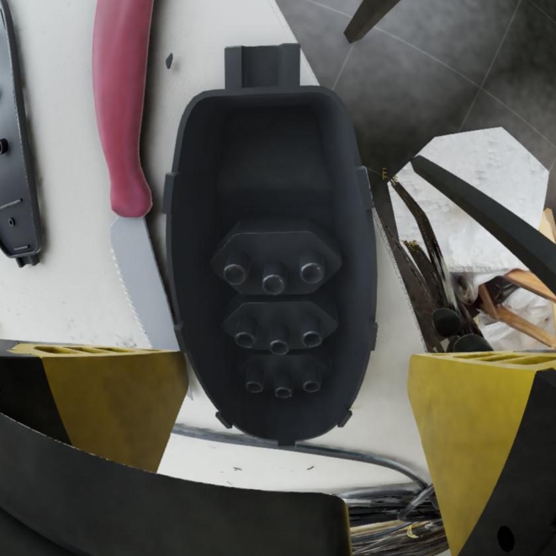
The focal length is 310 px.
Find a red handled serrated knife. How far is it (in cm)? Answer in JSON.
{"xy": [121, 99], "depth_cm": 7.1}
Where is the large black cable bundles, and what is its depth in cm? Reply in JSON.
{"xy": [428, 270], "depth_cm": 91.3}
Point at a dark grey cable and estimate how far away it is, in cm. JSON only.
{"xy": [235, 439], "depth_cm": 16.2}
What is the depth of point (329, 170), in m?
0.09
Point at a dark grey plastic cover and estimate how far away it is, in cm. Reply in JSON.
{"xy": [291, 300], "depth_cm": 10.0}
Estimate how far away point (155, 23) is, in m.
0.07
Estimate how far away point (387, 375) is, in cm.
14.2
